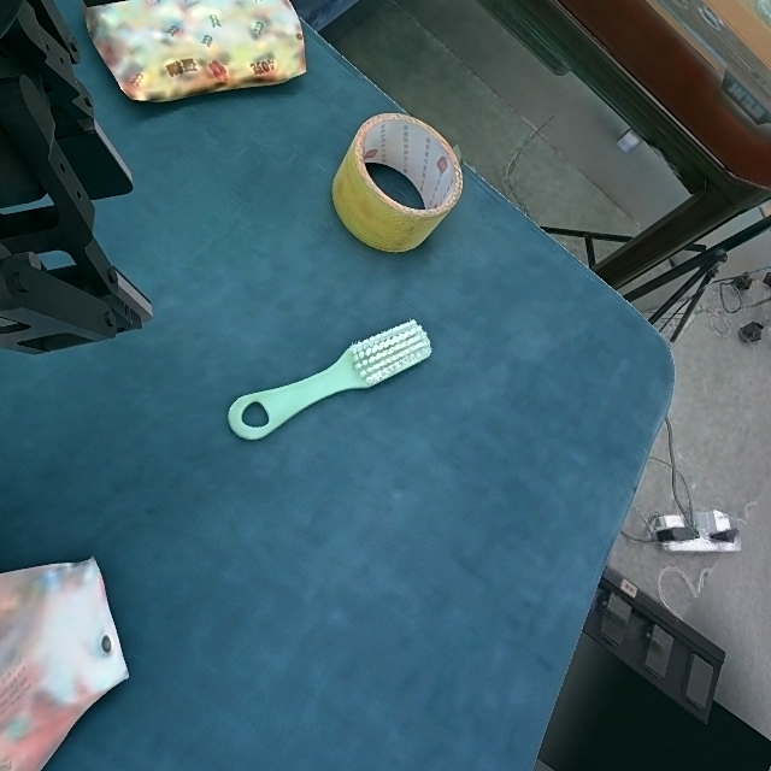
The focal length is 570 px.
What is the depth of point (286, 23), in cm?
44.6
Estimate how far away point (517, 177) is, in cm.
164.5
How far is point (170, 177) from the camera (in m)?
0.403
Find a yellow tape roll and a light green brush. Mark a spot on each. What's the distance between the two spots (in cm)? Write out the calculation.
Yellow tape roll: at (392, 219), depth ≈ 41.8 cm
Light green brush: at (355, 368), depth ≈ 41.1 cm
Difference across the image ≈ 11.3 cm
Depth difference = 41.8 - 41.1 = 0.7 cm
Total distance = √(difference across the image² + depth difference²) = √(11.3² + 0.7²) = 11.3 cm
